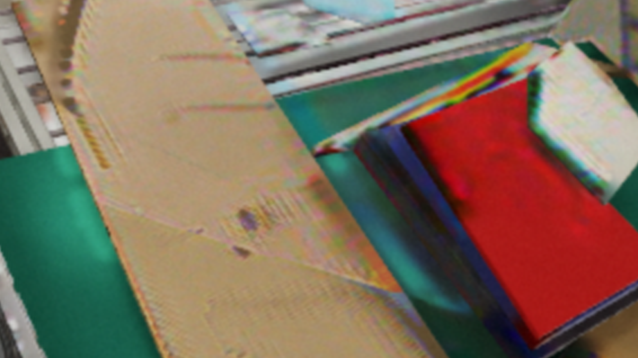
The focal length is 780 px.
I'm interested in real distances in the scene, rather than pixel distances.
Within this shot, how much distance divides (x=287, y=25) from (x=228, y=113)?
165mm

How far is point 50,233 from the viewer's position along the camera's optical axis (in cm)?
57.0

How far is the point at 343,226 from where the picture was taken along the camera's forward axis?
67.1 cm

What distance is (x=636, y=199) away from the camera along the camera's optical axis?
835mm

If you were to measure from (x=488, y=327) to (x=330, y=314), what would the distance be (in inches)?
5.25

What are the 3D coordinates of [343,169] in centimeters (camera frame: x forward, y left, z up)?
(72.1, -2.0, 0.9)

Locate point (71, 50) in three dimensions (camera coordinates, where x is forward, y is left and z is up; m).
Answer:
(0.689, 0.229, 0.119)

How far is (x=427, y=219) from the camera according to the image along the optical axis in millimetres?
686

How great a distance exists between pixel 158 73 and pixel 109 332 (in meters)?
0.267

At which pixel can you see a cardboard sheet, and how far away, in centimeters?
[158,124], 66.9 centimeters

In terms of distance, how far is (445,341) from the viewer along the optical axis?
0.642 metres

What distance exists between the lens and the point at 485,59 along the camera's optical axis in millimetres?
907

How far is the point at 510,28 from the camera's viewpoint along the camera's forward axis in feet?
3.180

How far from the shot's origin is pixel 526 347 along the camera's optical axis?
637 millimetres
